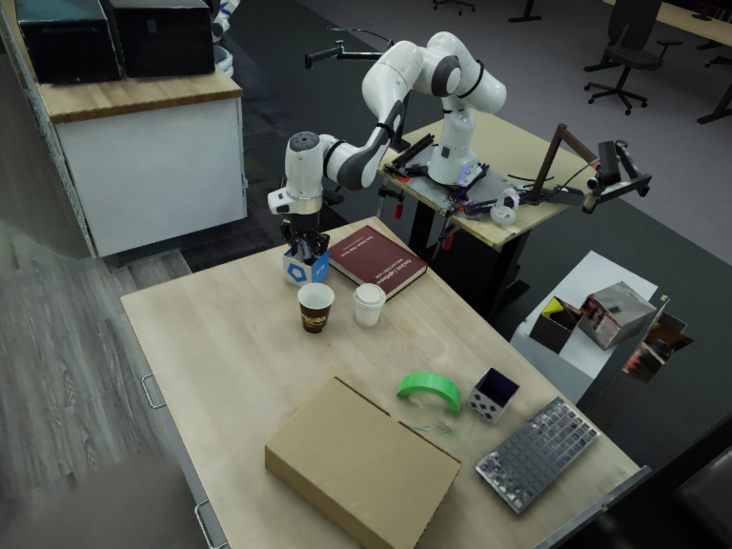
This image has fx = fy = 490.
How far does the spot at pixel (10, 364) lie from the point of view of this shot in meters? 2.07 meters
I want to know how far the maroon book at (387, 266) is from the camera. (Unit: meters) 1.41 meters
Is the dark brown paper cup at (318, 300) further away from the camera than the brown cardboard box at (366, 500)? Yes
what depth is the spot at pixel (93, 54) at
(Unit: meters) 2.07 meters
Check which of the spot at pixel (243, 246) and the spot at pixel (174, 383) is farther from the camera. The spot at pixel (243, 246)
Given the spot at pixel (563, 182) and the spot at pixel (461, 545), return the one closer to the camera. The spot at pixel (461, 545)
